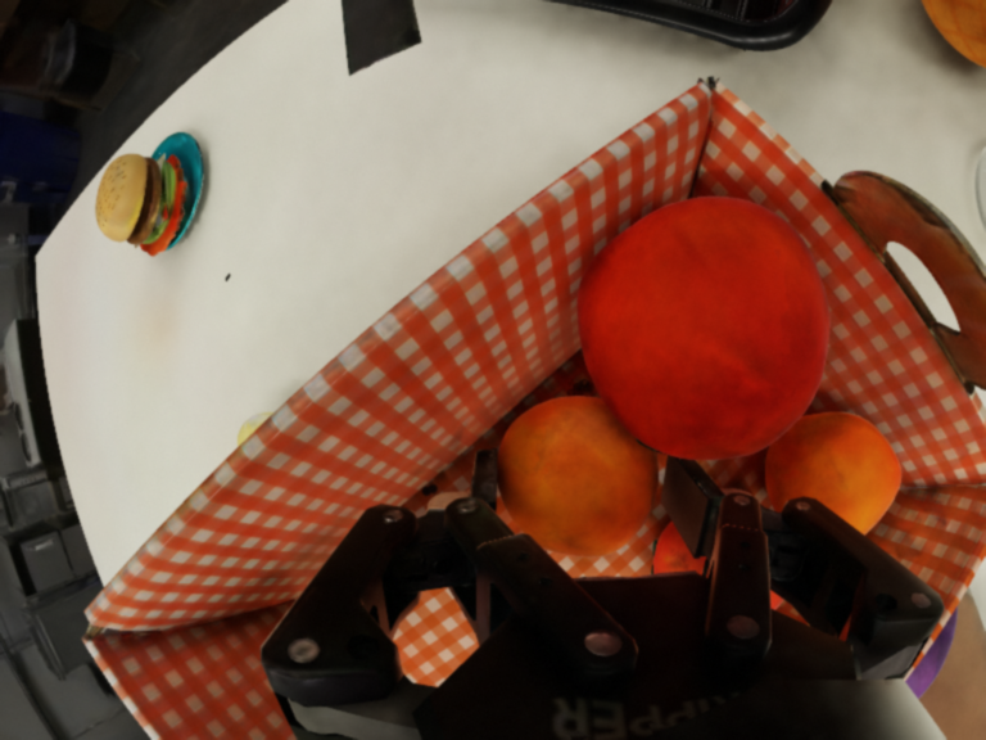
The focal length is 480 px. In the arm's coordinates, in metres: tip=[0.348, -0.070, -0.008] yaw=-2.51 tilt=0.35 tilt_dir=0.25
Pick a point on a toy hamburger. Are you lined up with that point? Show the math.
Toy hamburger: at (145, 213)
Spot straight below the gripper: (587, 457)
Gap right in the image ≈ -0.310 m
Gap up in the image ≈ 0.130 m
Image right, in the arm's axes = (cos(yaw), sin(yaw)) = (cos(-2.51), sin(-2.51)) = (-0.807, -0.590)
Image up, in the arm's axes = (-sin(yaw), cos(yaw)) = (0.590, -0.807)
Move = gap right · image right + gap up · image up = -0.310 · (-0.807, -0.590) + 0.130 · (0.590, -0.807) = (0.327, 0.078) m
Goal = tip + move = (0.348, -0.070) + (0.327, 0.078) = (0.675, 0.008) m
Distance to move = √(0.327² + 0.078²) = 0.336 m
Lined up (within 0.02 m)? 0.336 ≥ 0.02, so no
